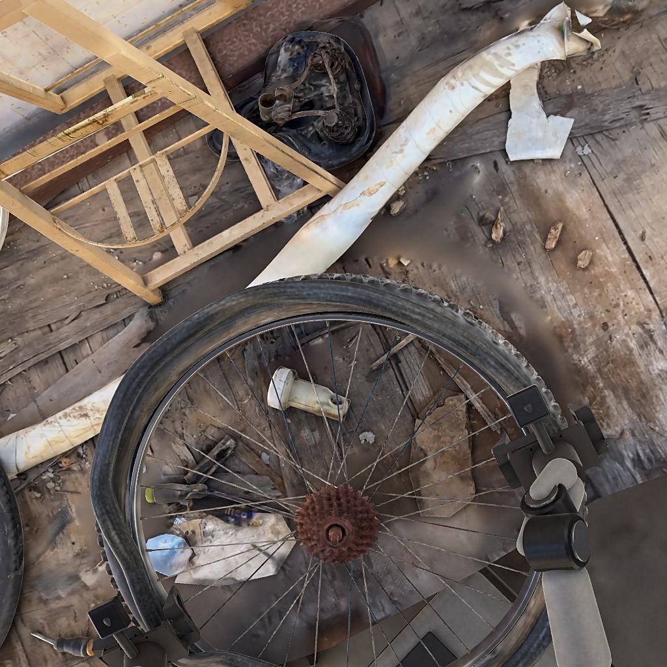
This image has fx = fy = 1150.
Along the camera's viewing axis, the white scrap at pixel [524, 142] is 1.67m out.
Straight-line distance, the white scrap at pixel [524, 142] to the white wrapped pipe at pixel [512, 53]: 0.15m.
Going straight from the surface at [165, 359] to the bicycle wheel at pixel [344, 521] covers 0.32m.
The 3D distance between the black bicycle tire at pixel [113, 518] and the surface at [189, 137] comes to 0.54m.
From the surface at [127, 363] to the surface at [633, 606] it is 1.14m.
A straight line from the surface at [189, 660] to the surface at [133, 413] would be 0.37m long.
Seen from the camera, the white wrapped pipe at pixel [512, 53] lies at a depth of 1.56m.
